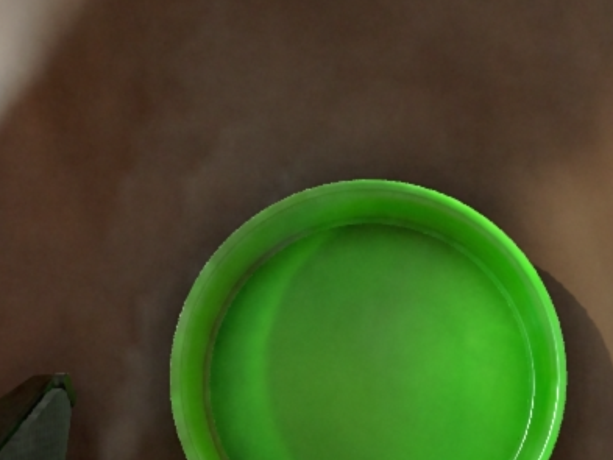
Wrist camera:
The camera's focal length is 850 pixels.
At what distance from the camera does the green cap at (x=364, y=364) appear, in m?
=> Approximately 0.132 m.
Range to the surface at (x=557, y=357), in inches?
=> Depth: 4.7 in.
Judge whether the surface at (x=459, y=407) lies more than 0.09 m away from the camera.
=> Yes.
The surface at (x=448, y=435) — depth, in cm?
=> I'd estimate 12.8 cm.
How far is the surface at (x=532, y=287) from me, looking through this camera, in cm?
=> 12.3 cm from the camera.
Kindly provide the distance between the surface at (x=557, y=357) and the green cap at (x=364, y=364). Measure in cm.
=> Best guess: 3.0 cm.
